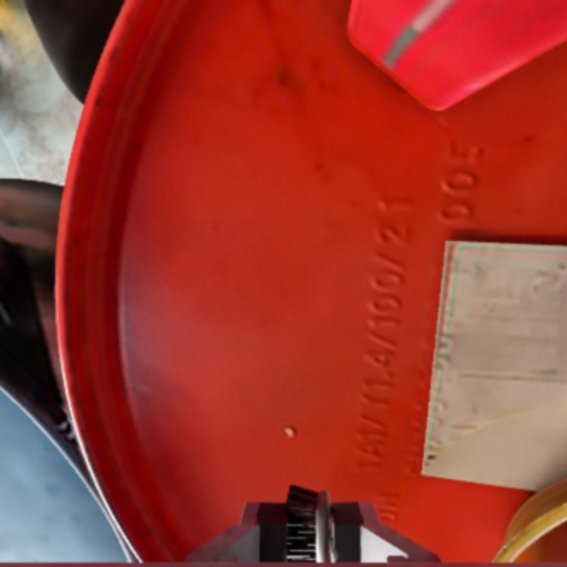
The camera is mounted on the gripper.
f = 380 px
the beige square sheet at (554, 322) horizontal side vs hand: right
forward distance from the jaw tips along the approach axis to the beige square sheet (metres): 0.044
